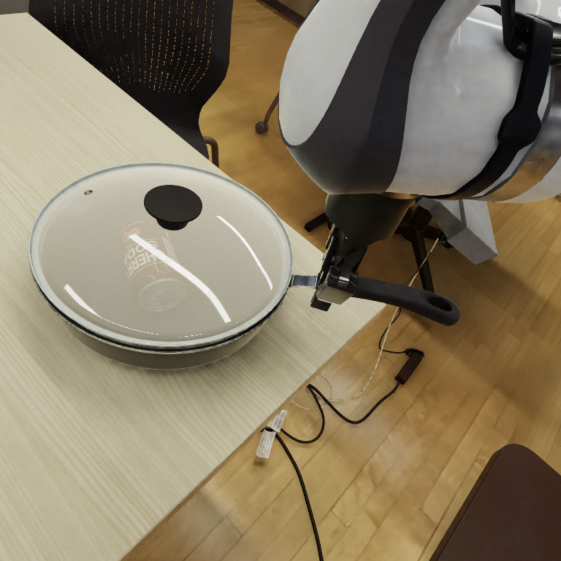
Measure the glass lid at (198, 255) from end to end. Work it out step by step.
Real span ≈ 27.2 cm
Edge pixels: (28, 255), (293, 255)
Span in pixels = 293 - 28 = 265 px
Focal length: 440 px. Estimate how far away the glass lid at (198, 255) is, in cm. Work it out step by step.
Distance from the camera = focal length · real span / span in pixels = 440 · 27.2 / 265 = 45.2 cm
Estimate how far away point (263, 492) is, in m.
1.08
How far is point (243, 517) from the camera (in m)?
1.03
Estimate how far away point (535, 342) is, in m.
1.69
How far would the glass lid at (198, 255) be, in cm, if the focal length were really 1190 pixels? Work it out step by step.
Distance from the camera = focal length · real span / span in pixels = 1190 · 27.2 / 265 = 122.1 cm
